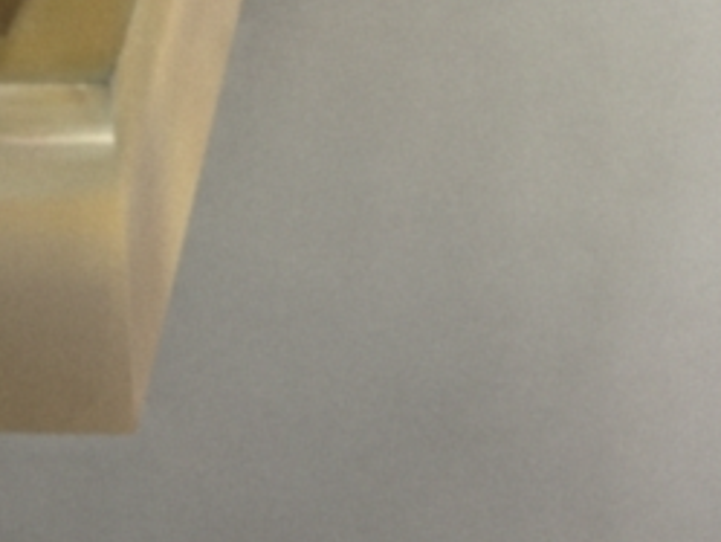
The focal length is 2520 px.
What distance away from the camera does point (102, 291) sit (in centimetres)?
18.1

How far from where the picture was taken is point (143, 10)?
0.622 feet

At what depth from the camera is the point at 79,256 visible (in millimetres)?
180

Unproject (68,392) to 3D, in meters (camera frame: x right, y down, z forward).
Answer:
(-0.021, 0.009, 0.185)

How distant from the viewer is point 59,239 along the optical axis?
179mm

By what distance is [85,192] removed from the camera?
0.177m

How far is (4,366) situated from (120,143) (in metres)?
0.020

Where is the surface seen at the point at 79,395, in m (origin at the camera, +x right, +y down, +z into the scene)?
(-0.020, 0.009, 0.185)

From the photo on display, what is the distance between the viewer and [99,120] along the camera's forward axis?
174 mm

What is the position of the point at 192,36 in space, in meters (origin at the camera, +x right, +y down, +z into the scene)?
(-0.015, -0.020, 0.221)

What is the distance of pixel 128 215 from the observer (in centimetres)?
18.2

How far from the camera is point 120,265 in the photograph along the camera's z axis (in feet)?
0.589

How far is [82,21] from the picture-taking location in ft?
0.602
